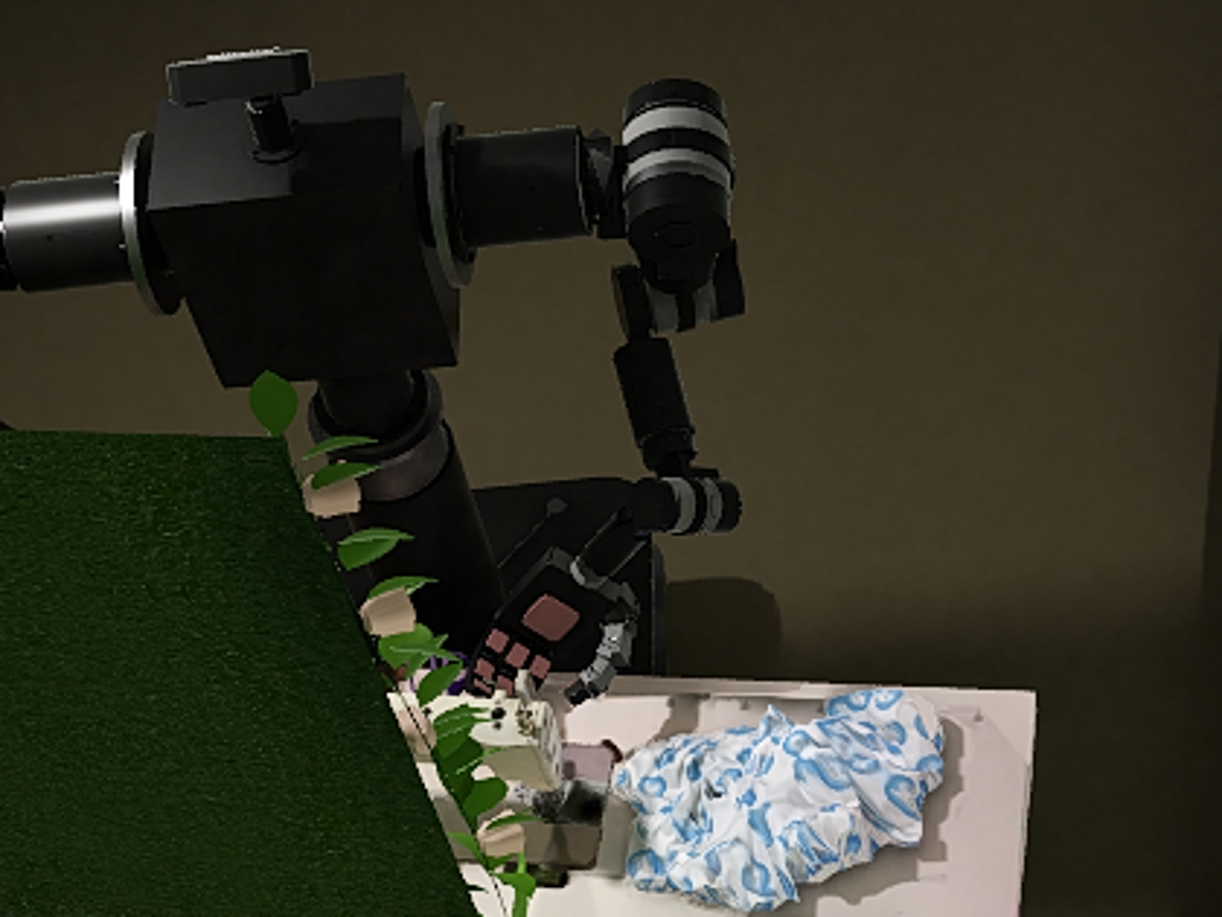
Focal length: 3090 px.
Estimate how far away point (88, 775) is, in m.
3.122
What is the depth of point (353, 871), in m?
3.220
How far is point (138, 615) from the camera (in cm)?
281.9
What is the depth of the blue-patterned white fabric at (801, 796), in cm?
394.0
